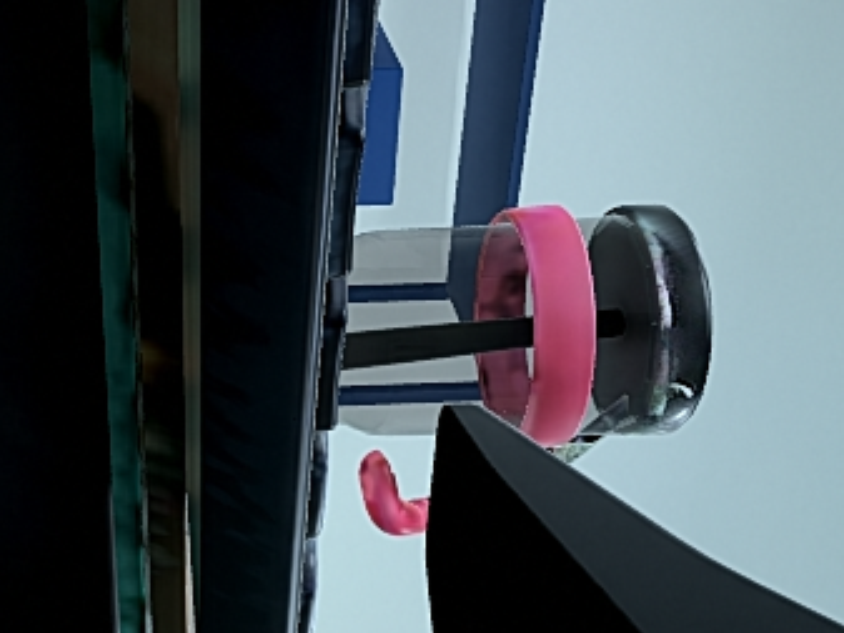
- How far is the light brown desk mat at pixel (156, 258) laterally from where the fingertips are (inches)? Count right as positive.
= -0.3
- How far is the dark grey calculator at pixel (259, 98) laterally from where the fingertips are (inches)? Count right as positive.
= 0.2
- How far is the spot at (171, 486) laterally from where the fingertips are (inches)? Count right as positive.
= -0.2
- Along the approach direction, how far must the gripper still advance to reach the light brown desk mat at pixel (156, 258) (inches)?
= 3.0
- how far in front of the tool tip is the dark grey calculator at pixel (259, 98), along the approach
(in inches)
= 1.0
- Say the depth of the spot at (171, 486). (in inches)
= 7.8
